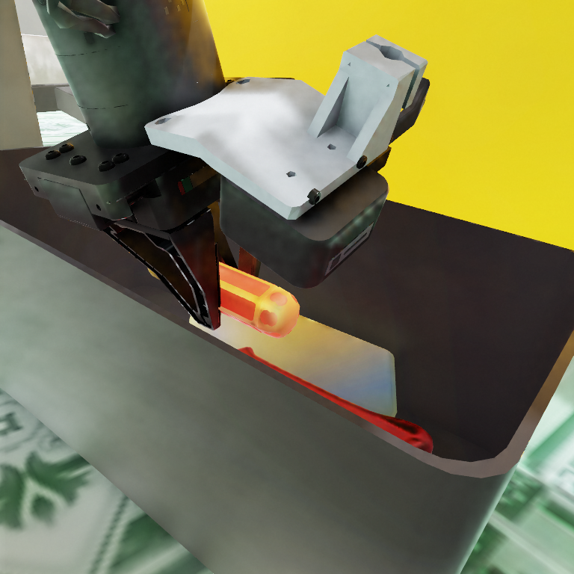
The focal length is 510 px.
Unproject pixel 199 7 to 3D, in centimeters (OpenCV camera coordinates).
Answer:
(-3.1, -9.7, 17.7)

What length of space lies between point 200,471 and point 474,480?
3.64 inches

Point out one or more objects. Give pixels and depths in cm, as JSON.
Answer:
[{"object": "yellow orange screwdriver", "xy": [247, 296], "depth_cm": 23.3}]

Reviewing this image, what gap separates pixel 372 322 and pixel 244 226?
147mm

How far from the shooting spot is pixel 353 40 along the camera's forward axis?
0.747 ft

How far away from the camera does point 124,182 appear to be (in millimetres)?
164

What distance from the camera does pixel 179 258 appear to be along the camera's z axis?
207 mm

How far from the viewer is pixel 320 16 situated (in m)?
0.231

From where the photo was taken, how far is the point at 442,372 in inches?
10.42

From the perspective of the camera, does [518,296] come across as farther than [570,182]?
Yes

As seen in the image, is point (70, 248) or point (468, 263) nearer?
point (468, 263)

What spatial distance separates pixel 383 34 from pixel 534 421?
0.573 ft

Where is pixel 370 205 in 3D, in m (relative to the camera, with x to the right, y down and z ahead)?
(0.026, -0.025, 0.156)

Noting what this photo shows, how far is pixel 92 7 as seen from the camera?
0.462 feet

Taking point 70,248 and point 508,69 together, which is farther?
point 70,248

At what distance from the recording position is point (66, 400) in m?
0.214

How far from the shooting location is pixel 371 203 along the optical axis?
0.156 metres

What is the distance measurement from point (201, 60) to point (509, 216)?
14.8cm
